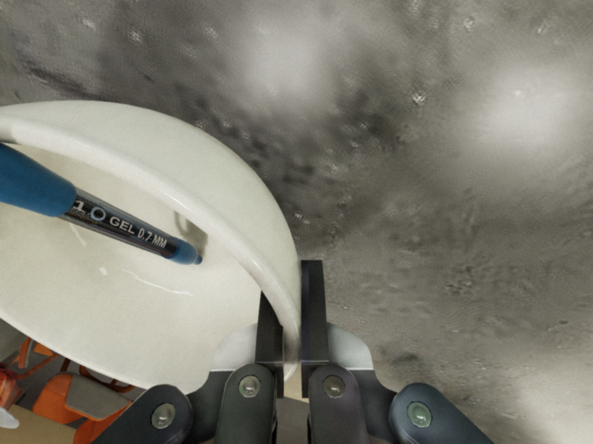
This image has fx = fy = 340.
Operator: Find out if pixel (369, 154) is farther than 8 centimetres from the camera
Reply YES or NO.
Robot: YES
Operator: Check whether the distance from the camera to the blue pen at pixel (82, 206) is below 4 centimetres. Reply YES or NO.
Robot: NO
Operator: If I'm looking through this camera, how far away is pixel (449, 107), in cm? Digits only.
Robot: 12.4
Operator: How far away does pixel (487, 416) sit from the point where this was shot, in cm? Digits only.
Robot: 26.2
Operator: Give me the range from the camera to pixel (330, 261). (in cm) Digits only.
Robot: 19.1
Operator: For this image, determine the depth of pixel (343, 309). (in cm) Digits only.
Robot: 21.6
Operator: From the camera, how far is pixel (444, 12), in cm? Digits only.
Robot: 10.7
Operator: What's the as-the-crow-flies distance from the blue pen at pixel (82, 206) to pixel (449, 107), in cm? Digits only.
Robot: 12.5
